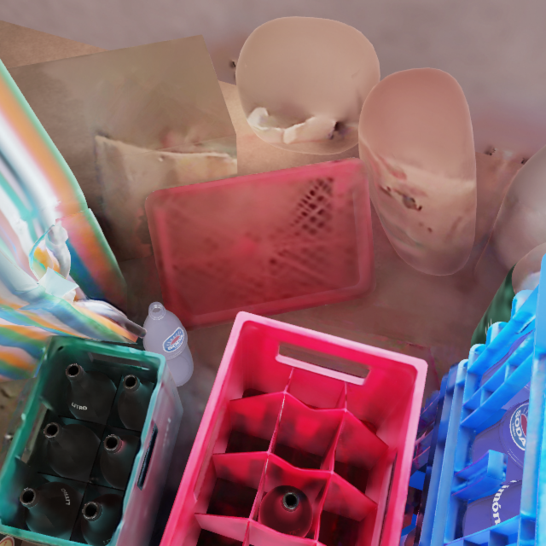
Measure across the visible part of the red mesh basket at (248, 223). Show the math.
Physical span ≈ 48.3 cm
Edges: (155, 263), (371, 226)
Span in pixels = √((371 - 155)² + (263 - 226)²) = 219 px
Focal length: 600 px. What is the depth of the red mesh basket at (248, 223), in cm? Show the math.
Distance from the camera = focal length · physical span / span in pixels = 600 · 48.3 / 219 = 132.3 cm
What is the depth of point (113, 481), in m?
1.026
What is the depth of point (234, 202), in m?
1.241
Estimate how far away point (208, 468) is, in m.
1.023
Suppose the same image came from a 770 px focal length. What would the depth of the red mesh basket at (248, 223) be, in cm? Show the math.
Distance from the camera = focal length · physical span / span in pixels = 770 · 48.3 / 219 = 169.8 cm
